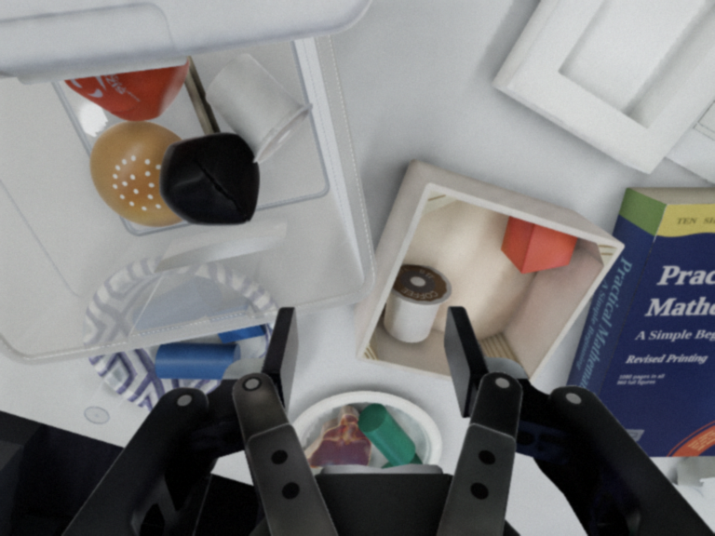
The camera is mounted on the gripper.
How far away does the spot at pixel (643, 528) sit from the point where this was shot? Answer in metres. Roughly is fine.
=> Around 0.09 metres
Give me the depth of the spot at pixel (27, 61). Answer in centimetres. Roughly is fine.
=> Around 14 centimetres
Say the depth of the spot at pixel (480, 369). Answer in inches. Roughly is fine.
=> Around 5 inches
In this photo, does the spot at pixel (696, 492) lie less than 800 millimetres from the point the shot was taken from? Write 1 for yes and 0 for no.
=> 1
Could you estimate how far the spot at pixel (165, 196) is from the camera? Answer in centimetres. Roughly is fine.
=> Around 23 centimetres
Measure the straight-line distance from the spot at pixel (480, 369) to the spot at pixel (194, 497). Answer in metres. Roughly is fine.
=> Around 1.45 metres
